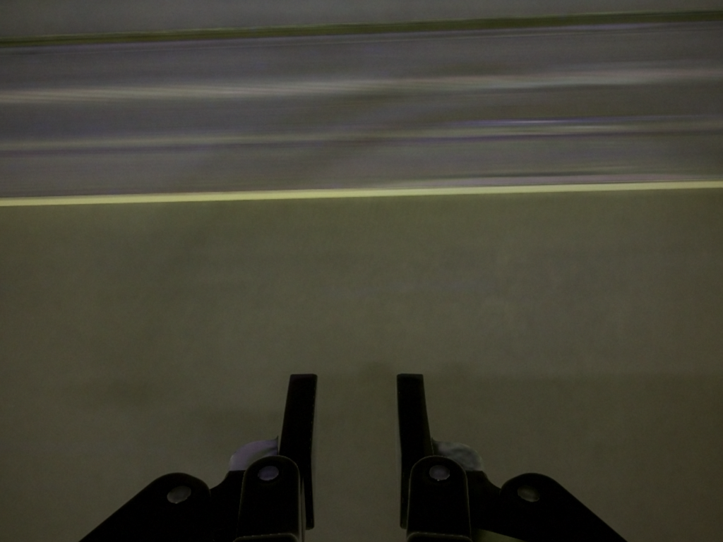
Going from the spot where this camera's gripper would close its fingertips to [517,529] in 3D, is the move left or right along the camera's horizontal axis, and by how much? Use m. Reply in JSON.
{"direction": "right", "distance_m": 0.033}

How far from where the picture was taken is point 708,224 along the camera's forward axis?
10.47 inches

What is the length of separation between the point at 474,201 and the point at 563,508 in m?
0.16

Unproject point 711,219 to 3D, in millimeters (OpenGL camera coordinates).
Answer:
(145, 21, -266)

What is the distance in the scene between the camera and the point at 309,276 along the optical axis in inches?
10.84

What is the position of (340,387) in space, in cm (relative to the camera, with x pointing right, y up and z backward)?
(-0.9, -5.0, -27.4)

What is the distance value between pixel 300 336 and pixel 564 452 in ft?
0.40

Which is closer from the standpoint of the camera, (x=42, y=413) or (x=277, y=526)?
(x=277, y=526)

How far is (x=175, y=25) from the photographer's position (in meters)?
0.28

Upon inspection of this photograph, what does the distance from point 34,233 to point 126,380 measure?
0.08m

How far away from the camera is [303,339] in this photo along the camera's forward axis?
0.28 metres

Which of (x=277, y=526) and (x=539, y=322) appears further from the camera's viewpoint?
(x=539, y=322)

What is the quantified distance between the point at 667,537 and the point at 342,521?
136mm

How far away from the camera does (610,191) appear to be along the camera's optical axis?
10.56 inches

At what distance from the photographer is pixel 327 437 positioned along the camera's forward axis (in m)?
0.28

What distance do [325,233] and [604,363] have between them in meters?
0.13

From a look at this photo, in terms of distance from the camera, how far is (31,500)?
282 millimetres

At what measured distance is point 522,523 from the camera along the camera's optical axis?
4.97 inches

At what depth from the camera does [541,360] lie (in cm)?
27.0

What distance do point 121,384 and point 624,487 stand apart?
8.62 inches

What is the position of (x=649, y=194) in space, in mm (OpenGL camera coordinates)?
(120, 32, -267)

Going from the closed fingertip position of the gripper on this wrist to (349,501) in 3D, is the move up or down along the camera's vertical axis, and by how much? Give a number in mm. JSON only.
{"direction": "down", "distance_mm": 61}

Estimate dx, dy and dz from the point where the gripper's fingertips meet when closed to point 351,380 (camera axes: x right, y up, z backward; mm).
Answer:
(-3, -9, -91)

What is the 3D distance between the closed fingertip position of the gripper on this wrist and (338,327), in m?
0.09

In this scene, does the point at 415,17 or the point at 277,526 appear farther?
the point at 415,17
